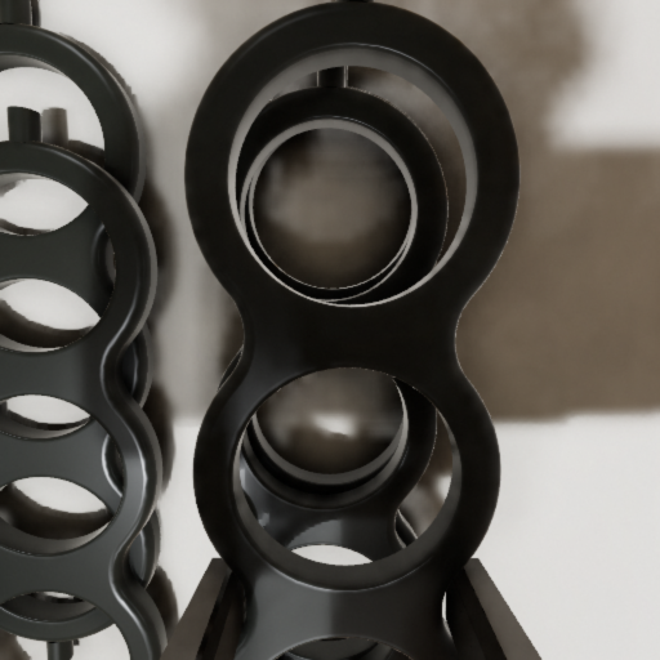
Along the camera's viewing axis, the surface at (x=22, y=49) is 10.4 cm out.
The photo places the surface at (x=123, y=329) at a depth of 10.6 cm.
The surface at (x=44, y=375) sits 10.7 cm from the camera.
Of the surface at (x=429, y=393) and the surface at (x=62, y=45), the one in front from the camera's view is the surface at (x=429, y=393).
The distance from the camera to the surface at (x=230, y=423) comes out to 7.8 cm.
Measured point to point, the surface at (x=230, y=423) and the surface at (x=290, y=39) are 6.8 cm apart.
